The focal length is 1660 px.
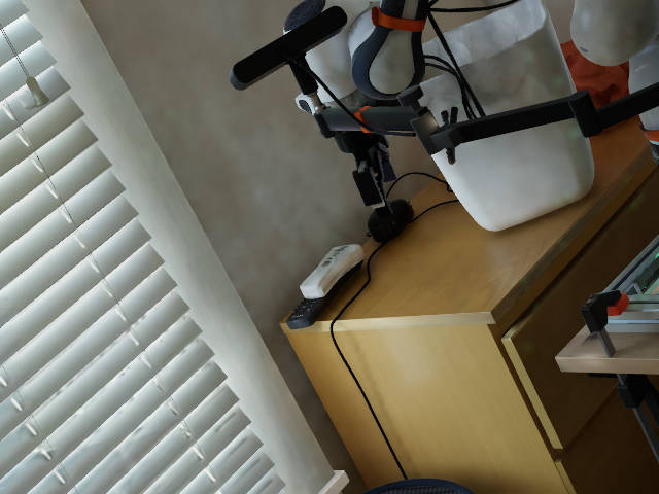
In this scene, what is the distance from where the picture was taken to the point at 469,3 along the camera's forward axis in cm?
324.3

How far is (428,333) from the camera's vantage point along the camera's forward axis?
8.308 ft

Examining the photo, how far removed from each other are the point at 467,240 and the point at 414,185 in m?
0.40

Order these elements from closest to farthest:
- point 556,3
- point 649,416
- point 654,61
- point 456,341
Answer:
1. point 654,61
2. point 456,341
3. point 649,416
4. point 556,3

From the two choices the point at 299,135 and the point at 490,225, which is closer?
the point at 490,225

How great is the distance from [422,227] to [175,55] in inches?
20.29

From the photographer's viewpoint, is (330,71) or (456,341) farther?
(456,341)

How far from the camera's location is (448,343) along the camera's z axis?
251.6 cm

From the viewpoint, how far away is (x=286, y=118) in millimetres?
2863

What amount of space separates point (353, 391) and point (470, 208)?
1.191 ft

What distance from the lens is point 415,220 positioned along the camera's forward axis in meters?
2.89

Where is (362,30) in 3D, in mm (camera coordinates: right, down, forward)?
(46, -299, 2293)

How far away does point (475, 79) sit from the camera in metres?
2.51

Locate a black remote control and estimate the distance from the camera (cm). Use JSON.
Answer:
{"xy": [304, 313], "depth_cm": 267.6}

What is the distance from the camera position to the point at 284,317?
281.7cm

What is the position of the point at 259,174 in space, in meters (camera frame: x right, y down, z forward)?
(-0.117, -0.122, 2.806)

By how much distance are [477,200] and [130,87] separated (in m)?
0.57

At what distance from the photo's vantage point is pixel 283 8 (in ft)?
9.45
